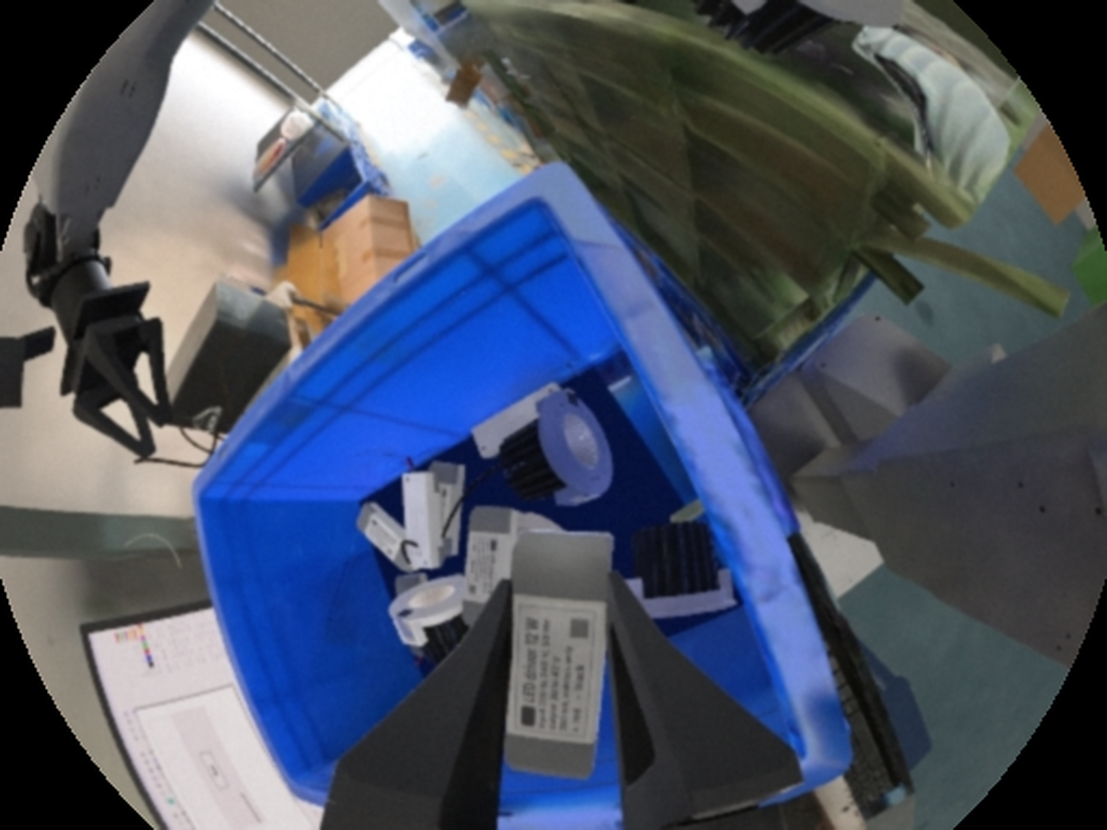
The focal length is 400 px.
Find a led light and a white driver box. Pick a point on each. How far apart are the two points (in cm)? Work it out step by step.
Led light: pixel (541, 470), depth ≈ 29.3 cm
White driver box: pixel (548, 673), depth ≈ 10.6 cm
Difference in the image plane ≈ 4.0 cm
Depth difference = 29.3 - 10.6 = 18.7 cm
Distance = sqrt(difference in the image plane^2 + depth difference^2) = sqrt(4.0^2 + 18.7^2) = 19.1 cm
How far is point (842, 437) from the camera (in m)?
0.695
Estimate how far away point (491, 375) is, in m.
0.293
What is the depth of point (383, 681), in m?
0.322
